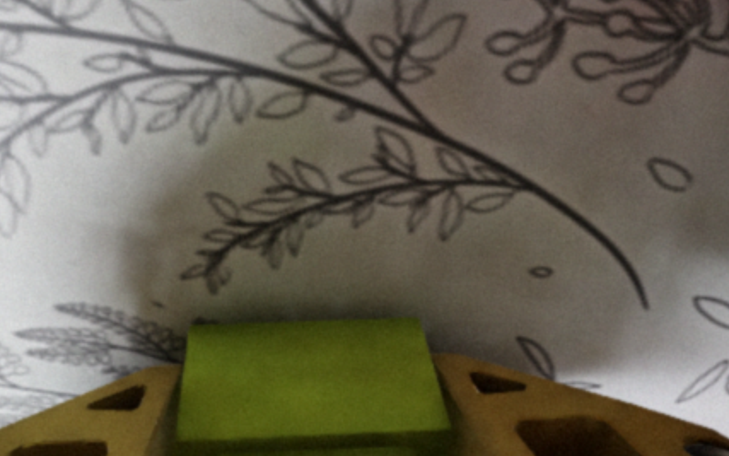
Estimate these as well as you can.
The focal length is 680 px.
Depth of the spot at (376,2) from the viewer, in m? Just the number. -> 0.071
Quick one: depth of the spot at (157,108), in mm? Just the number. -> 74
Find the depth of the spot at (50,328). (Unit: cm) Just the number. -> 9.0
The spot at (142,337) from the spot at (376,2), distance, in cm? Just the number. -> 5.5
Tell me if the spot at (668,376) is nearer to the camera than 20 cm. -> Yep.
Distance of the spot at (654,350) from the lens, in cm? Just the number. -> 10.7
